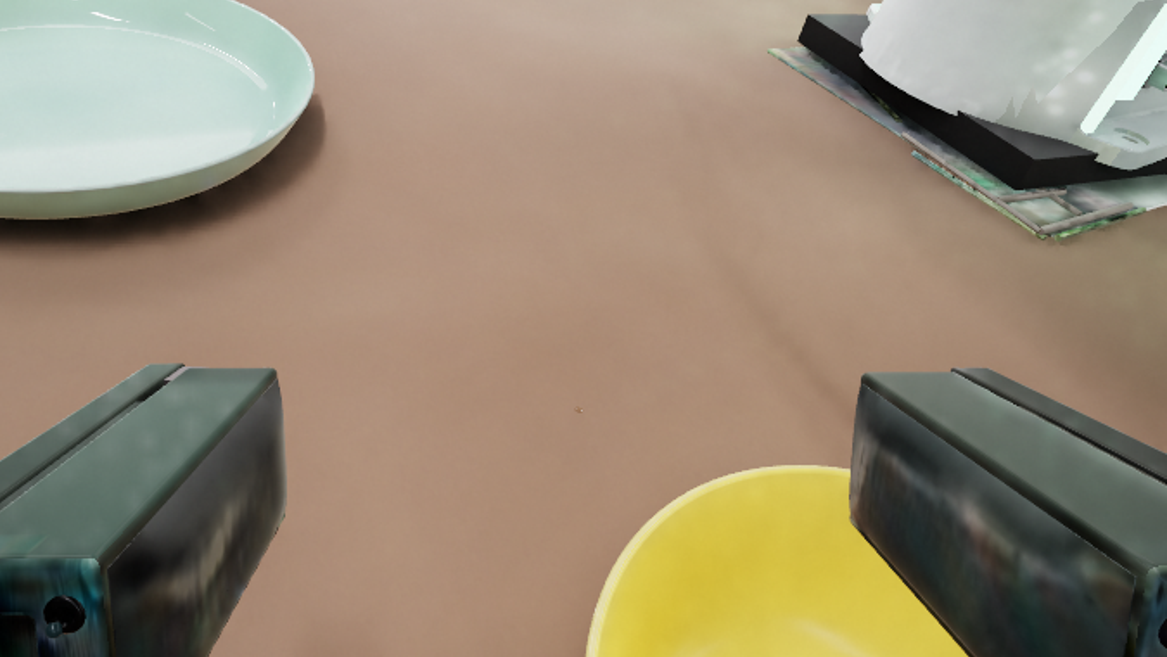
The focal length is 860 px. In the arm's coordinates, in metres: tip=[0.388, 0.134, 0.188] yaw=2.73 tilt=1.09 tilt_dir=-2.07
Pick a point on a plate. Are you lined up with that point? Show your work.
Plate: pixel (9, 99)
Going straight down, the gripper lands: below the image
Error right in the image ≈ -0.184 m
Error up in the image ≈ 0.227 m
Image right, in the arm's axes = (cos(yaw), sin(yaw)) = (cos(2.73), sin(2.73)) = (-0.916, 0.400)
Image up, in the arm's axes = (-sin(yaw), cos(yaw)) = (-0.400, -0.916)
Move = error right × image right + error up × image up = -0.184 × (-0.916, 0.400) + 0.227 × (-0.400, -0.916) = (0.078, -0.282) m
New position = tip + move = (0.388, 0.134) + (0.078, -0.282) = (0.466, -0.148) m
Length of the move = √(0.078² + (-0.282)²) = 0.293 m
Lined up (within 0.02 m)? 0.293 ≥ 0.02, so no
